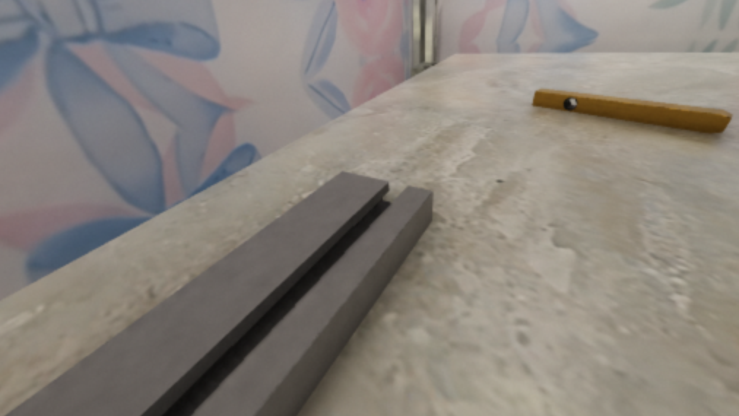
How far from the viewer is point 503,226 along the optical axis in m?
0.089

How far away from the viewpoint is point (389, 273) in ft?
0.240

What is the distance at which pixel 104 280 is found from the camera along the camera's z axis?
0.089m

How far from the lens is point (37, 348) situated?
7.2cm

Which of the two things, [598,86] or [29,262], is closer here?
[29,262]

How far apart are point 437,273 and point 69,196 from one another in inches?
6.78

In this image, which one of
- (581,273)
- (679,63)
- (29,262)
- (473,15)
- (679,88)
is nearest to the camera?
(581,273)

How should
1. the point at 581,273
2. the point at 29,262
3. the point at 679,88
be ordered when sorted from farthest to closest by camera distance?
the point at 679,88
the point at 29,262
the point at 581,273

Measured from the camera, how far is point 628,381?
0.049m

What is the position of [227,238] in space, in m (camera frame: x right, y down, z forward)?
(-0.046, 0.010, 0.100)

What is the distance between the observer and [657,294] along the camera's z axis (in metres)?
0.063

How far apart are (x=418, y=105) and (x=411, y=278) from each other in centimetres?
16.0

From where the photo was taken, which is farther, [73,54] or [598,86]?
[598,86]

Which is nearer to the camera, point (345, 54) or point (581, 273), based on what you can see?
point (581, 273)

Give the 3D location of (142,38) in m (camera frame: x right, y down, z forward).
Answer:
(-0.112, -0.085, 0.157)

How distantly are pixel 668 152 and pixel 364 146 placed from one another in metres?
0.136

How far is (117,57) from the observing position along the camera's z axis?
15.0 centimetres

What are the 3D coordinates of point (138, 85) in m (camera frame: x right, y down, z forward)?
(-0.116, -0.062, 0.159)

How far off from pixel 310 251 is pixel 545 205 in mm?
80

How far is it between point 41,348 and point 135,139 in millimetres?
122

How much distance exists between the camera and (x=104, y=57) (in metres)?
0.146

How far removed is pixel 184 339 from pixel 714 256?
126 millimetres

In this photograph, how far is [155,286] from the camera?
0.277 ft
